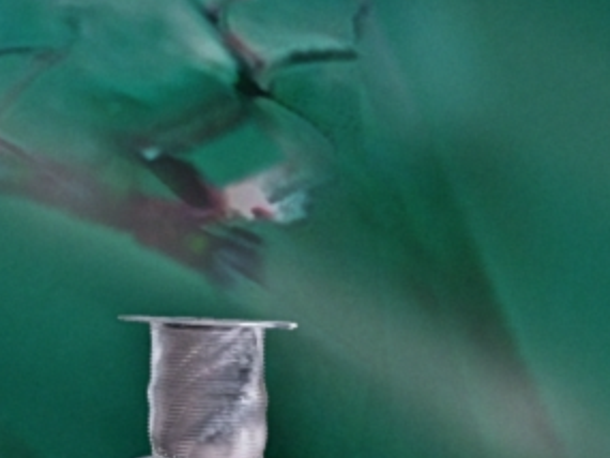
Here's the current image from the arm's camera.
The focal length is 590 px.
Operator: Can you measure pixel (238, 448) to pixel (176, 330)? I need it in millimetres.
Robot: 45 millimetres.
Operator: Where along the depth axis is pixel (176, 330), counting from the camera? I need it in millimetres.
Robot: 196 millimetres.
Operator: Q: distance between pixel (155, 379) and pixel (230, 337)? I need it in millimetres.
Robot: 32 millimetres.
